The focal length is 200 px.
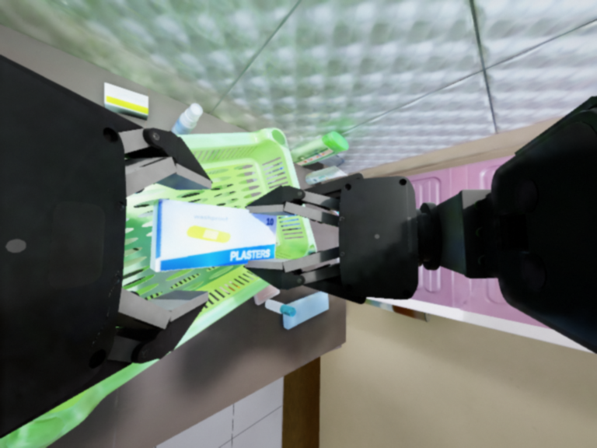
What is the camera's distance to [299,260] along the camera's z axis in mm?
161

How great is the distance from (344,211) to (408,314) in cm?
124.4

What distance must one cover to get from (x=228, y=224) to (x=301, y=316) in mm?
458

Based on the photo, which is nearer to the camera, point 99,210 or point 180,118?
point 99,210

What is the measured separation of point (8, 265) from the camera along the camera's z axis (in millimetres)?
43

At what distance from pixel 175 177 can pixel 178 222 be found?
0.035 m

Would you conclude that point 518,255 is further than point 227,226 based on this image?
No

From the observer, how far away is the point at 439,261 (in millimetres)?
131

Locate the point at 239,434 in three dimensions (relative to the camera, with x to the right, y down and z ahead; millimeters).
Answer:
(-372, 1315, 1261)

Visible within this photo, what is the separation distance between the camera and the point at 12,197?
43 mm

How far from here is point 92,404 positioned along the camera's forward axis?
0.491 ft

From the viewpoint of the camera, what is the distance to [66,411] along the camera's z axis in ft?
0.449

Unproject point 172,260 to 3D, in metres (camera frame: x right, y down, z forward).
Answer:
(-0.085, 0.025, 0.136)

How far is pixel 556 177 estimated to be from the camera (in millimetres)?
41

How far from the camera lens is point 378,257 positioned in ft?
0.425

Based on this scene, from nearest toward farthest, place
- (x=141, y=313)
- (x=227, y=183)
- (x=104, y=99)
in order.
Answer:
1. (x=141, y=313)
2. (x=227, y=183)
3. (x=104, y=99)
